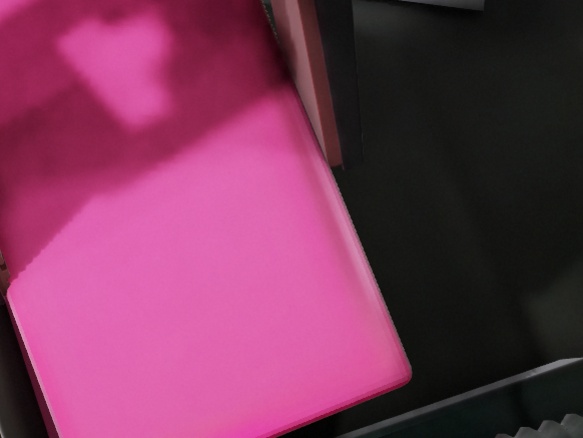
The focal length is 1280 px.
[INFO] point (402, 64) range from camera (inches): 14
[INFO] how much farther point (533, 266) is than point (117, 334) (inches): 4
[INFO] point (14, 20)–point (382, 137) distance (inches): 5
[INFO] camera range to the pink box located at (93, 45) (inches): 11
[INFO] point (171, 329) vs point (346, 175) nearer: point (171, 329)
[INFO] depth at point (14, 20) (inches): 10
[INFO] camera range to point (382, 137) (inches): 14
